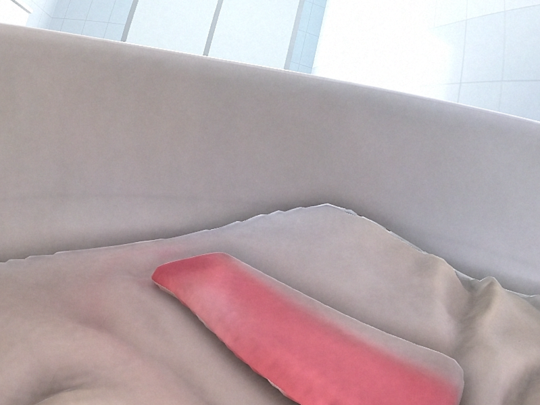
From the camera, how far is the point at <263, 83>?
149 millimeters
Give me the depth of the point at <473, 126>.
130 millimeters
Estimate depth: the pink bar seen at <282, 343>.
57 millimeters
How far is the point at <444, 232> from where the picture was taken?
128 millimeters
If you measured straight from the pink bar seen at <282, 343> to the point at <444, 232> with a ruler, what would you get?
107 millimeters
Of the point at <122, 275> and the point at <165, 216>, which has the smaller depth?
the point at <122, 275>
